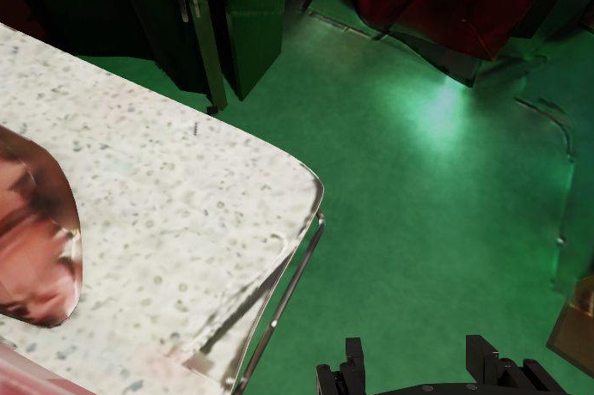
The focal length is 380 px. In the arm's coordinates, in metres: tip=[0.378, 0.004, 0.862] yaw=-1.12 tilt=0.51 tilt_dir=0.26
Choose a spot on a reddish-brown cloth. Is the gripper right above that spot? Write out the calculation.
Reddish-brown cloth: at (27, 206)
Spot straight below the gripper: (308, 383)
Gap right in the picture: about -0.315 m
Gap up in the picture: about 0.152 m
Picture right, in the arm's axes = (cos(yaw), sin(yaw)) = (cos(-1.12), sin(-1.12)) = (0.436, -0.900)
Picture up, in the arm's axes = (-sin(yaw), cos(yaw)) = (0.900, 0.436)
Move = gap right * picture right + gap up * picture up = -0.315 * (0.436, -0.900) + 0.152 * (0.900, 0.436) = (-0.001, 0.350) m
Target = tip + move = (0.378, 0.004) + (-0.001, 0.350) = (0.377, 0.354) m
Distance to move = sqrt((-0.001)^2 + 0.350^2) = 0.350 m
Lined up (within 0.02 m)? 0.350 >= 0.02, so no
